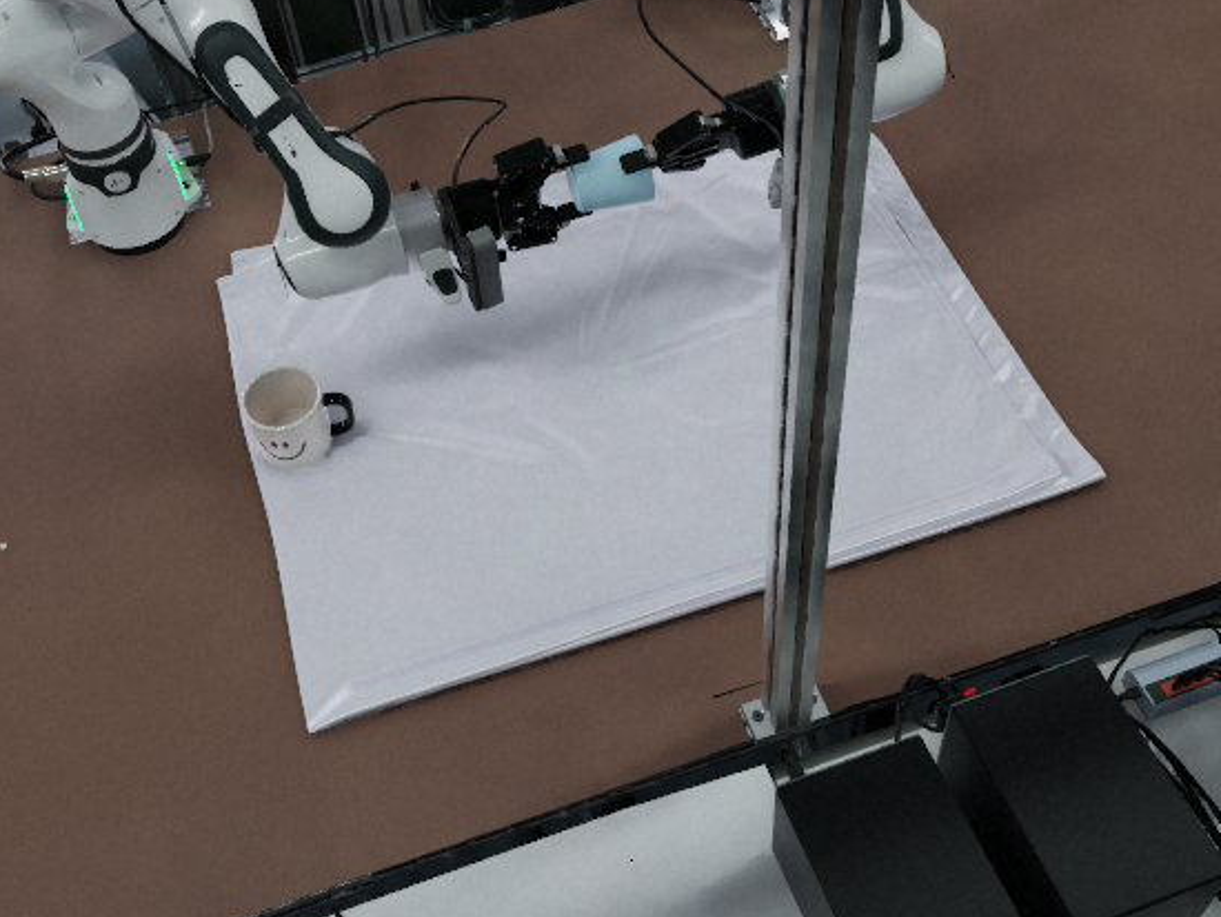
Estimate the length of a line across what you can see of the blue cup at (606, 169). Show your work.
Actual size: about 6.7 cm
Edges: (600, 149), (619, 206)
Size in the image = sqrt((619 - 600)^2 + (206 - 149)^2) = 60 px
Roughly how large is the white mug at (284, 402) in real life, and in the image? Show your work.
Actual size: about 12.1 cm
Edges: (259, 375), (328, 449)
Size in the image = sqrt((328 - 259)^2 + (449 - 375)^2) = 101 px
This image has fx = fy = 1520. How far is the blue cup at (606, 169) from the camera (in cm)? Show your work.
Distance = focal length * actual size / size in the image = 1520 * 6.7 / 60 = 169.7 cm
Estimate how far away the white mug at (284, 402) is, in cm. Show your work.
Distance = focal length * actual size / size in the image = 1520 * 12.1 / 101 = 182.1 cm
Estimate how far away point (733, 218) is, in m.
2.004
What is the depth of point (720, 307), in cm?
191.0
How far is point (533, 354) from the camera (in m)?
1.894
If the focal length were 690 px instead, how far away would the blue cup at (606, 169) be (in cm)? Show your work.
Distance = focal length * actual size / size in the image = 690 * 6.7 / 60 = 77.0 cm
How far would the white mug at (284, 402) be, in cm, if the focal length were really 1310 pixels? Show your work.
Distance = focal length * actual size / size in the image = 1310 * 12.1 / 101 = 156.9 cm
